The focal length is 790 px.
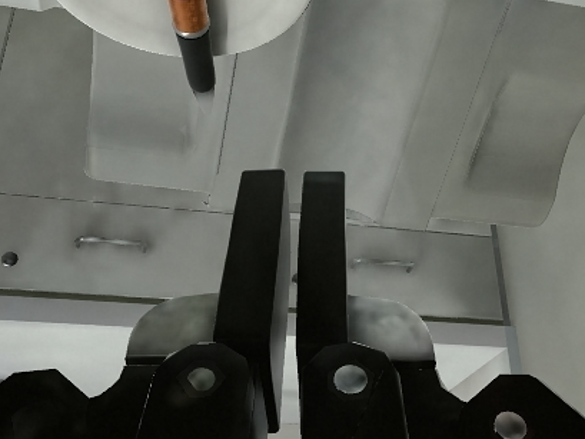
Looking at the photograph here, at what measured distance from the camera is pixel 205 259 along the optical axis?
4.283 ft

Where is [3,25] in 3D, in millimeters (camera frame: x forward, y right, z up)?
(1434, -518, 350)

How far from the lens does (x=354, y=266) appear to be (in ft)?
4.405

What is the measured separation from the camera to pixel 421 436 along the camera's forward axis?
95 mm

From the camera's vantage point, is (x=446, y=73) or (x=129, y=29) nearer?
(x=129, y=29)

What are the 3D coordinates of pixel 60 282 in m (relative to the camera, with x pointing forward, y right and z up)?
(1.242, -0.354, -0.095)

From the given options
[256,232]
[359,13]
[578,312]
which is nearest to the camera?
[256,232]

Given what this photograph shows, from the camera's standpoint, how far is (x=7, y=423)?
9.2cm

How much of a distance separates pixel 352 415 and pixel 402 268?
1293 mm

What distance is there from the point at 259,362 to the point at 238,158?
1.463 feet

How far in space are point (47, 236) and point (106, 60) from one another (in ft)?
2.666

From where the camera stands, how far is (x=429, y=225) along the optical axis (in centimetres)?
142.0

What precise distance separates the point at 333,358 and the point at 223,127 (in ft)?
1.455

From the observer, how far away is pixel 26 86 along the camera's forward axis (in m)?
1.386

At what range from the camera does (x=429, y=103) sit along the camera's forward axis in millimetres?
529

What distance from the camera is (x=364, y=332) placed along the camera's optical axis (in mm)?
106

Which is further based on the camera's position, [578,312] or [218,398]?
[578,312]
